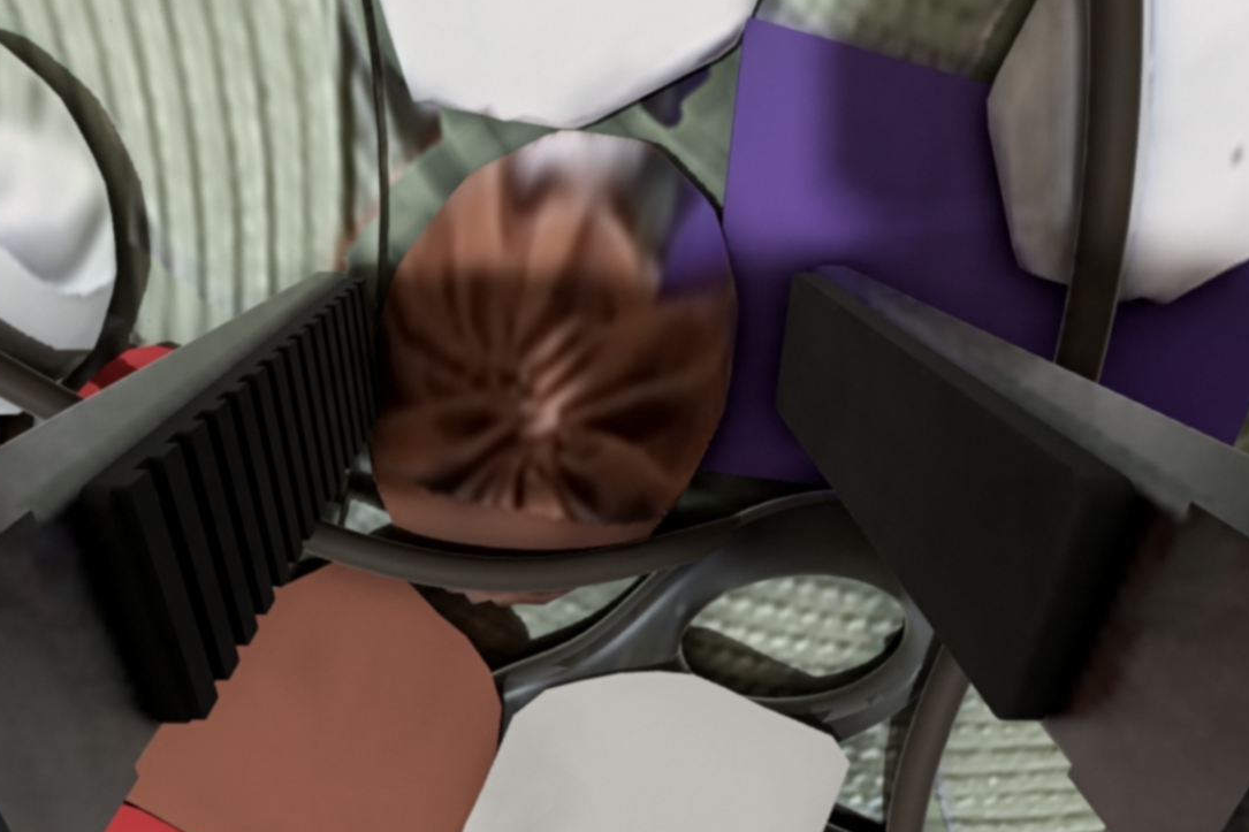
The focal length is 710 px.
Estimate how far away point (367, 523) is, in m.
0.122
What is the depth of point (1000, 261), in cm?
10.6
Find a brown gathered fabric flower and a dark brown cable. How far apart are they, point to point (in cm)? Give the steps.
Brown gathered fabric flower: at (594, 308), depth ≈ 10.1 cm
Dark brown cable: at (1097, 257), depth ≈ 9.1 cm
Gap across the image ≈ 6.4 cm
Depth gap = 10.1 - 9.1 = 1.0 cm
Straight-line distance = sqrt(gap across the image^2 + depth gap^2) = sqrt(6.4^2 + 1.0^2) = 6.5 cm
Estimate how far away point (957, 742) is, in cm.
13.4
